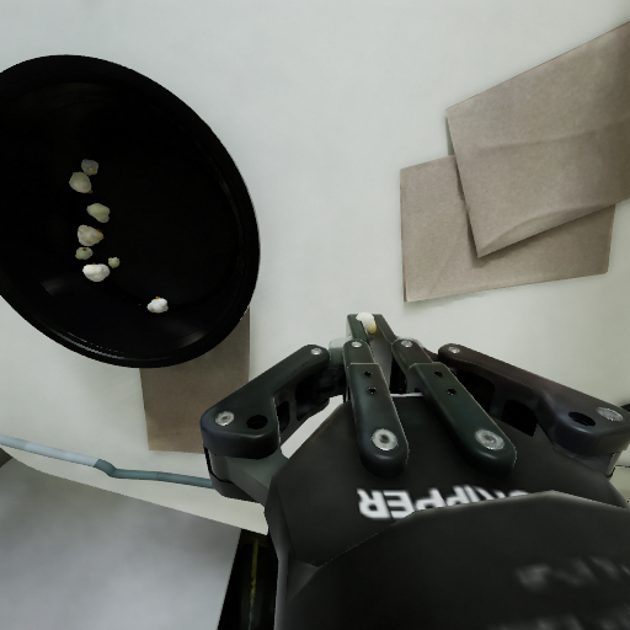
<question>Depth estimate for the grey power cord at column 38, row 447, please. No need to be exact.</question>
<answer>About 0.27 m.</answer>
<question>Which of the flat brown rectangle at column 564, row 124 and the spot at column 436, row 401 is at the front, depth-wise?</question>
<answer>The spot at column 436, row 401.</answer>
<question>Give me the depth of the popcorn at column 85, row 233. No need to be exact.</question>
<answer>About 0.21 m.</answer>
